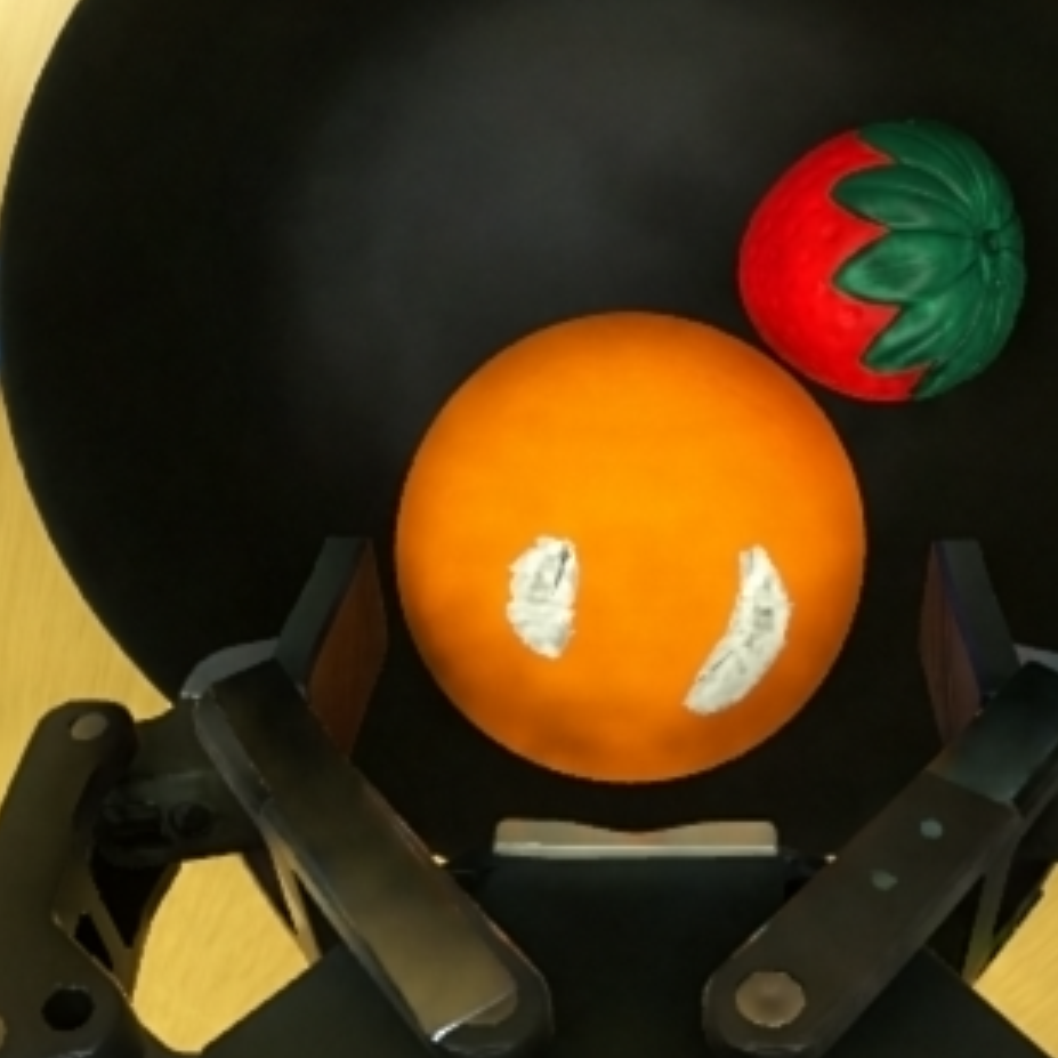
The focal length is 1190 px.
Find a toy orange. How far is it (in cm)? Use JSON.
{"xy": [604, 460], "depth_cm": 15.8}
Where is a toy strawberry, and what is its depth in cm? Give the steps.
Pixel: (933, 303)
Endpoints: (740, 260), (1020, 260)
Size in pixels = 1020 - 740 = 280 px
Physical size: about 4.1 cm
Distance = focal length * physical size / size in pixels = 1190 * 4.1 / 280 = 17.4 cm
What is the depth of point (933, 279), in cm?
15.7
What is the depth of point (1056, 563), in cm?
18.7
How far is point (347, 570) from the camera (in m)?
0.17
